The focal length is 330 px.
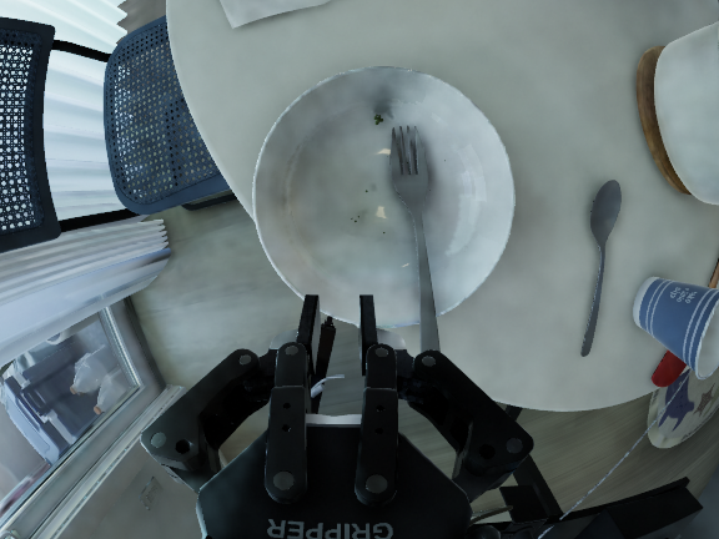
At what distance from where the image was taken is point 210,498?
0.239 ft

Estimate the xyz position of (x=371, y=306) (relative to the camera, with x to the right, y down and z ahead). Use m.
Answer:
(0.006, 0.018, 0.157)

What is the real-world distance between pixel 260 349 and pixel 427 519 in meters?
1.152

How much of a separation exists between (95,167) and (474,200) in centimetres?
104.7

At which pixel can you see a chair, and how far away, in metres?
(35, 145), 0.345 metres

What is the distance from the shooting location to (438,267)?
247 mm

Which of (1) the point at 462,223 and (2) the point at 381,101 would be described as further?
(1) the point at 462,223

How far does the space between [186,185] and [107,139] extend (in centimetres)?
24.9

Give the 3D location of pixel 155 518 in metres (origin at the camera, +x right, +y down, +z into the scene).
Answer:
(-0.689, 0.866, 0.730)

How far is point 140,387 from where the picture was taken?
1.013 m

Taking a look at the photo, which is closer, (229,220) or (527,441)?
(527,441)

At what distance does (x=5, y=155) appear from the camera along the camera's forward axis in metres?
0.286

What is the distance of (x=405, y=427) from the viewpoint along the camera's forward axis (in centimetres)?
120.2

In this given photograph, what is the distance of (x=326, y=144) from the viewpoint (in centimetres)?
23.2

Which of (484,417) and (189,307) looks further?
(189,307)

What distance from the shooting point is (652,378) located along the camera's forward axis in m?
0.296

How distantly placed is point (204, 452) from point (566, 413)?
162.0 centimetres

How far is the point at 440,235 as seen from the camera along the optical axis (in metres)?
0.250

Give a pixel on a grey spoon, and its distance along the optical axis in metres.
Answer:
(608, 211), 0.251 metres
